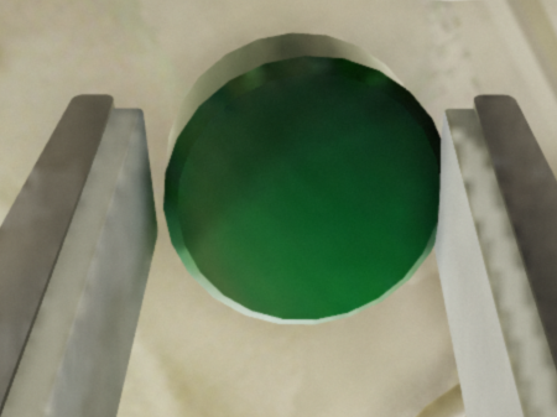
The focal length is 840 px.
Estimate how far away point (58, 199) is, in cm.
7.3
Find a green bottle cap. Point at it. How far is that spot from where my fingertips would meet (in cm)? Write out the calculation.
Where the fingertips would meet: at (294, 170), depth ~ 9.2 cm
Green bottle cap: at (353, 204), depth ~ 8.9 cm
Ahead = object depth - fingertip depth = 8.9 - 9.2 = -0.3 cm
Right of the fingertips ~ 0.6 cm
Down from the fingertips ~ 0.3 cm
Total distance = sqrt(ahead**2 + right**2 + down**2) = sqrt((-0.3)**2 + 0.6**2 + 0.3**2) = 0.7 cm
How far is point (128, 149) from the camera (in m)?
0.080
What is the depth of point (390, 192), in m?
0.089
